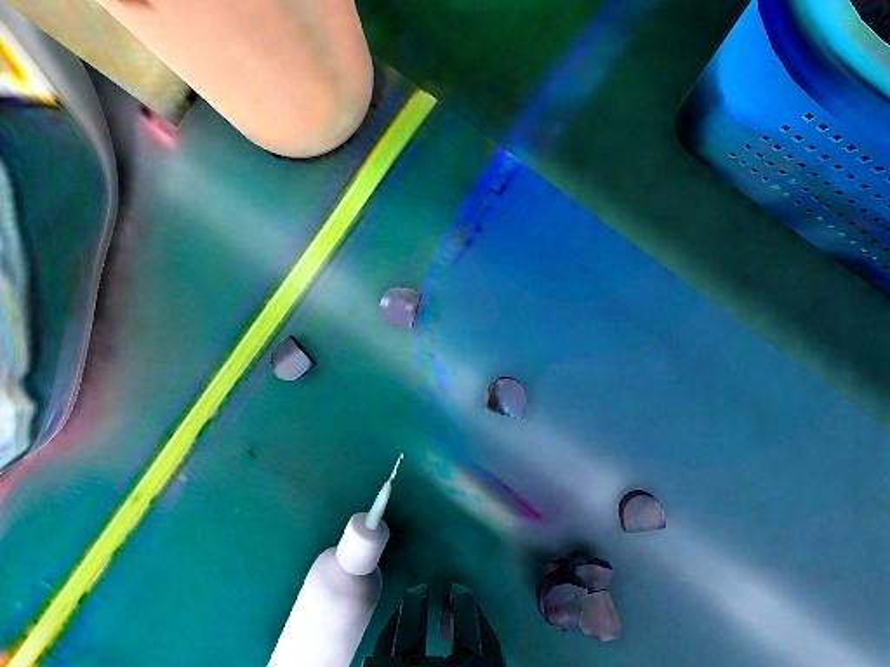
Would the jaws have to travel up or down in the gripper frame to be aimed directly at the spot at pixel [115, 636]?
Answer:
down
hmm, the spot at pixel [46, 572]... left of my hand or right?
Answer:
left
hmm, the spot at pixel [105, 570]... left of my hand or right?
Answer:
left
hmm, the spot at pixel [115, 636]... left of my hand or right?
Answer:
left
